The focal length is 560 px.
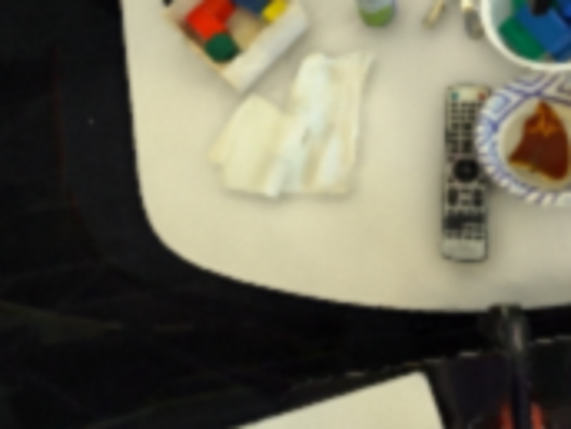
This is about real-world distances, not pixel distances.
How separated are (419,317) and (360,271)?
741 millimetres

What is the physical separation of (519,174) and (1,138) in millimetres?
1632

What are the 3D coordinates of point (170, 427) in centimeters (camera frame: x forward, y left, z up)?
(146.6, 26.7, -50.4)

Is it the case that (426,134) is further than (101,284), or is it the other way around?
(101,284)

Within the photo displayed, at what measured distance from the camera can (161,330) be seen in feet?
4.988

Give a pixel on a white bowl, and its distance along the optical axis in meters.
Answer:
[496, 1], 0.624 meters

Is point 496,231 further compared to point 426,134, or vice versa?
point 426,134

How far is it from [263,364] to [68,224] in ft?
2.271

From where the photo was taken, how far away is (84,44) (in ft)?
5.815

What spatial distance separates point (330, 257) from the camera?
668 millimetres

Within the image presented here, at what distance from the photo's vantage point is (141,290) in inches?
61.33

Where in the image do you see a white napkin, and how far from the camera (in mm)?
(320,81), 707 mm

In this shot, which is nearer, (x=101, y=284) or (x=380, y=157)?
(x=380, y=157)

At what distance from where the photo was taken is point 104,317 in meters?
1.574

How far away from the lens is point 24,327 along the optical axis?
1637mm

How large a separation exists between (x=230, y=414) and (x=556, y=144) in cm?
108.1

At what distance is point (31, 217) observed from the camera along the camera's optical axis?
1701 millimetres

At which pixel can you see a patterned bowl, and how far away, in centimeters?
[502, 134], 63.1 centimeters

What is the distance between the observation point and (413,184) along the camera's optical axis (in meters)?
0.654

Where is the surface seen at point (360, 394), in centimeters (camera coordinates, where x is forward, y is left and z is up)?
(46.9, -6.3, -14.1)
